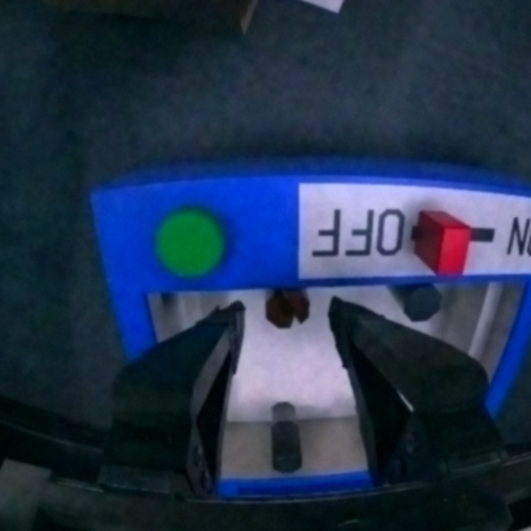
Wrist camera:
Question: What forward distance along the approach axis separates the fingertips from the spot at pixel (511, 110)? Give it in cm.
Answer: 7.1 centimeters

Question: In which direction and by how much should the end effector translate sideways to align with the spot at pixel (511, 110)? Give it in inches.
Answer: right 5.8 inches

